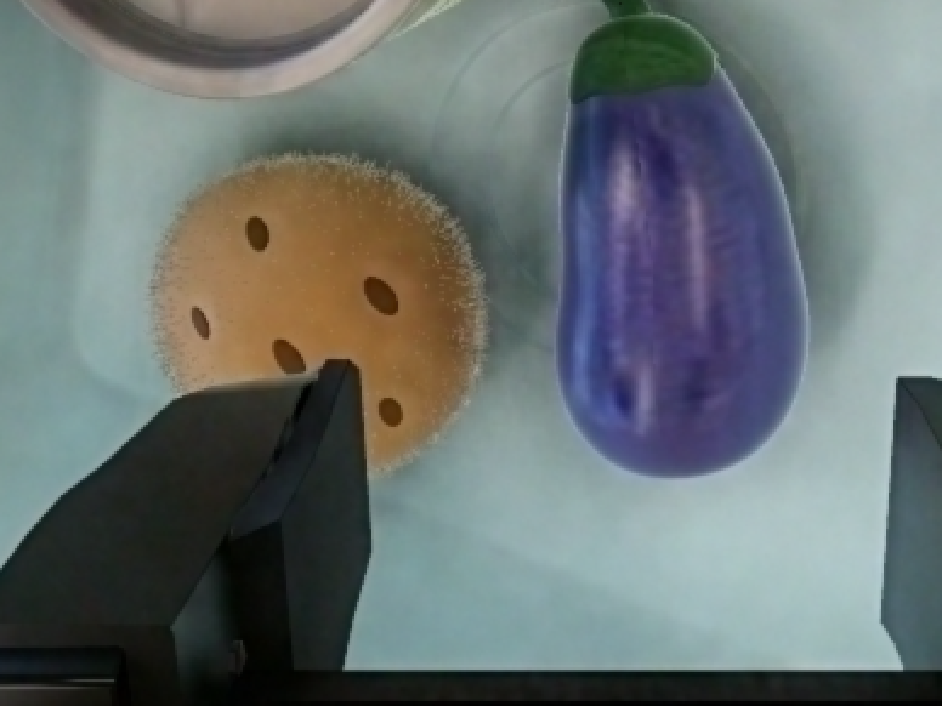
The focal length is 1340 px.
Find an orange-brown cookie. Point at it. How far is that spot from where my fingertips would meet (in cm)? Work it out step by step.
Where the fingertips would meet: at (629, 490), depth ~ 13.3 cm
Orange-brown cookie: at (394, 302), depth ~ 20.7 cm
Ahead = object depth - fingertip depth = 20.7 - 13.3 = 7.4 cm
Right of the fingertips ~ -3.4 cm
Down from the fingertips ~ -2.2 cm
Distance = sqrt(ahead**2 + right**2 + down**2) = sqrt(7.4**2 + (-3.4)**2 + (-2.2)**2) = 8.4 cm
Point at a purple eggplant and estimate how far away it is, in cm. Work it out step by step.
Pixel: (676, 294)
Opposite edges: (676, 480), (690, 26)
Size in the image = sqrt((690 - 676)**2 + (480 - 26)**2) = 454 px
Physical size ~ 6.6 cm
Depth = focal length * physical size / size in the image = 1340 * 6.6 / 454 = 19.5 cm
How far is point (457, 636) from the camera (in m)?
0.24
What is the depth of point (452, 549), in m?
0.25
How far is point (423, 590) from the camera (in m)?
0.24
